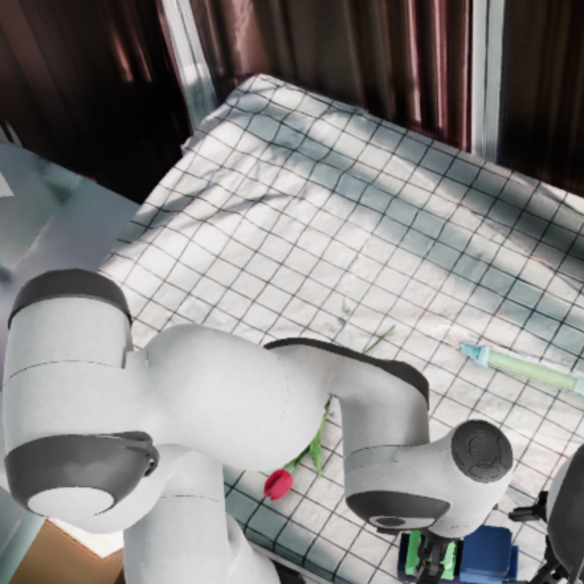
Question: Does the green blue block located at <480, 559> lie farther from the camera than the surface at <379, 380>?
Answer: yes

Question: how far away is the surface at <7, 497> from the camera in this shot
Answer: 237.3 centimeters

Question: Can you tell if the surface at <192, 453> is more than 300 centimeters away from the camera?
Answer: no

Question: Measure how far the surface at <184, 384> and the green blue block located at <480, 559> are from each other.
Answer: 64.6 centimeters

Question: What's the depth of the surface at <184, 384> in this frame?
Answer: 98.3 centimeters

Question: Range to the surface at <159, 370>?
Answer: 99.3 centimeters

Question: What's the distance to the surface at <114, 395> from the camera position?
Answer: 98.2 centimeters

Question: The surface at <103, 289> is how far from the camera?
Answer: 103.5 centimeters

